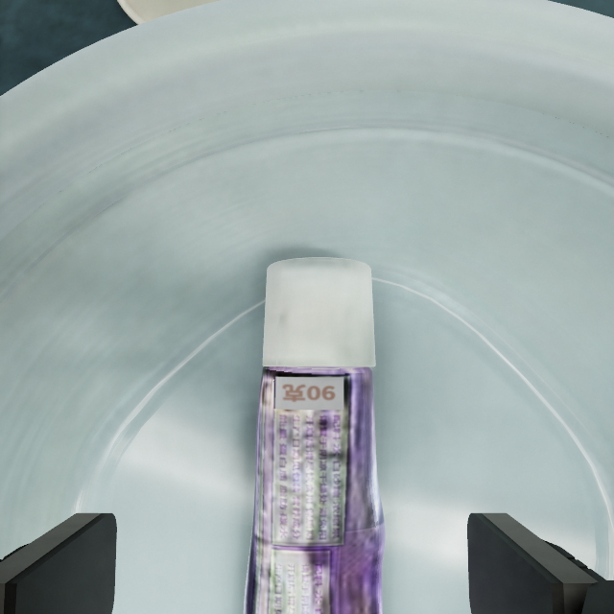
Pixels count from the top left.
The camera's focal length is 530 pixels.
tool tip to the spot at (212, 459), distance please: Approximately 7.5 cm.
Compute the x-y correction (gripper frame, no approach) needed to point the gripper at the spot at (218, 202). The gripper should go 2.1 cm left and 8.3 cm up.
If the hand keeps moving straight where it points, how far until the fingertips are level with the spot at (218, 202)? 2.5 cm.
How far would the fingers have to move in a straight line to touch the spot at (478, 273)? Looks like 10.7 cm.
